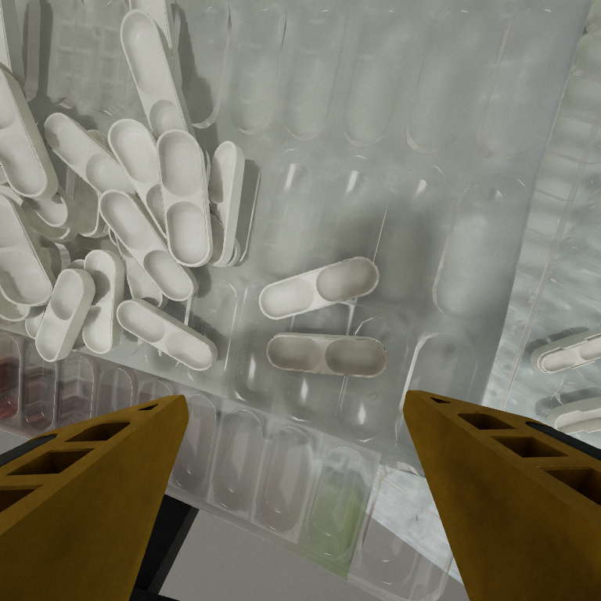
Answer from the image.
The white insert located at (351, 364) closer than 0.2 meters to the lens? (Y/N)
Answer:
Y
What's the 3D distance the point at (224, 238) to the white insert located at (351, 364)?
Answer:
0.094 meters
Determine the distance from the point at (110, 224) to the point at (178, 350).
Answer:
0.076 meters
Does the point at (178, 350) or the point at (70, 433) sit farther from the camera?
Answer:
the point at (178, 350)
